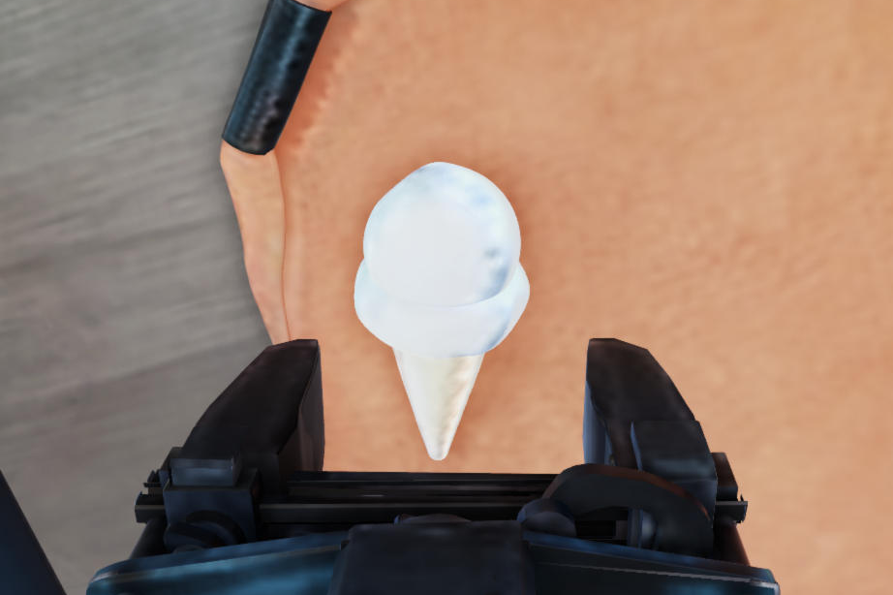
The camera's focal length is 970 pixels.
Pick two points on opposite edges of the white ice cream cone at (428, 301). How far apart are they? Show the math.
Real span ≈ 4.0 cm
Endpoints: (360, 265), (502, 340)
Span in the image = √((502 − 360)² + (340 − 265)²) = 161 px
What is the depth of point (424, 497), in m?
0.162
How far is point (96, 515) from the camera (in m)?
0.299
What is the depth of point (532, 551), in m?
0.141
